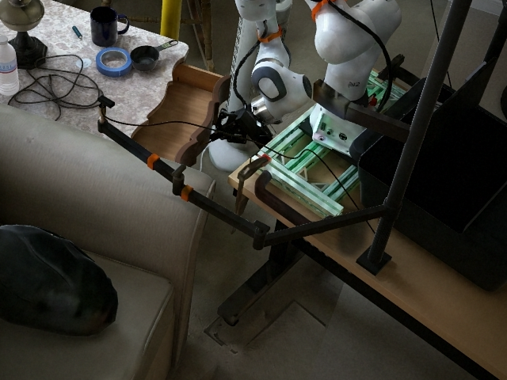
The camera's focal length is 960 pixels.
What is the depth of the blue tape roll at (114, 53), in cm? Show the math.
Actual size ≈ 10.5 cm
Edges: (96, 62), (131, 62)
Size in pixels = 131 − 96 = 35 px
Depth = focal length × actual size ÷ size in pixels = 960 × 10.5 ÷ 35 = 288.0 cm
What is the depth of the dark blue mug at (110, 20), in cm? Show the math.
Actual size ≈ 12.0 cm
Edges: (110, 7), (110, 46)
Size in pixels = 46 − 7 = 39 px
Depth = focal length × actual size ÷ size in pixels = 960 × 12.0 ÷ 39 = 295.4 cm
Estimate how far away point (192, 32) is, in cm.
390.5
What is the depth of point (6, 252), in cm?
225.9
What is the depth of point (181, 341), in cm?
286.7
